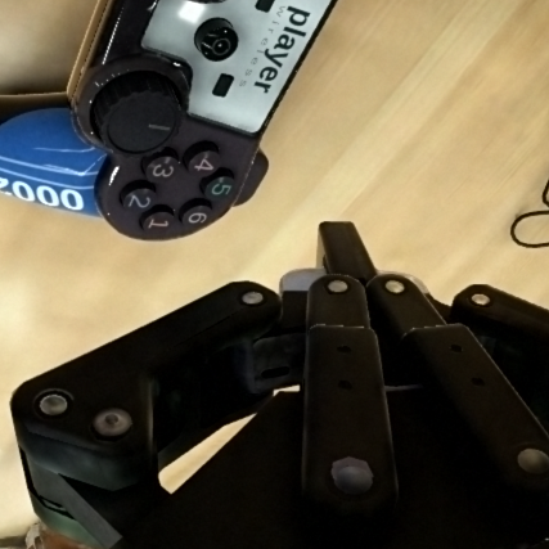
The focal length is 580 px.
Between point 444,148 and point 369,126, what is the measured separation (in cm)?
5.1

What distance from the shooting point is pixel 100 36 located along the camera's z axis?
0.388 feet

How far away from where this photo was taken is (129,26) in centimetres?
11.6

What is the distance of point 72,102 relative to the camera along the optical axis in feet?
0.431

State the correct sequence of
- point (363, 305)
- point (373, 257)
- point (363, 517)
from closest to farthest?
point (363, 517)
point (363, 305)
point (373, 257)

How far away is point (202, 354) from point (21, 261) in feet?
0.503

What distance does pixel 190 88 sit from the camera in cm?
13.7

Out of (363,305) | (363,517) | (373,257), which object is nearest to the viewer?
(363,517)

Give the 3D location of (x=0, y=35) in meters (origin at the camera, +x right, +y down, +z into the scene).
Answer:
(-0.083, -0.069, 0.150)

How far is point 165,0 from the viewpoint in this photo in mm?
118

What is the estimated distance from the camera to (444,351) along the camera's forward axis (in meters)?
0.095

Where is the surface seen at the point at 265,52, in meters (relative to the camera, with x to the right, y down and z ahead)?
(-0.002, -0.057, 0.141)

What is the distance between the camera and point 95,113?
0.127 metres

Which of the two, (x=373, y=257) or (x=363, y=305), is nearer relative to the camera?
(x=363, y=305)

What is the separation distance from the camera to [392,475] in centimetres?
7.1

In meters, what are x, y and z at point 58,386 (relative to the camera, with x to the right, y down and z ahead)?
(-0.033, 0.018, 0.086)

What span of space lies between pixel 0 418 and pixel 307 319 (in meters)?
0.275

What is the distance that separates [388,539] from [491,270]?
35.0 cm

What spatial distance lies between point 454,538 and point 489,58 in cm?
21.9

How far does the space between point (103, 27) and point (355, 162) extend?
0.501ft

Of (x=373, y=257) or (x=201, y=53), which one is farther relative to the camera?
(x=373, y=257)

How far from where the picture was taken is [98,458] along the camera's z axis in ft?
0.251
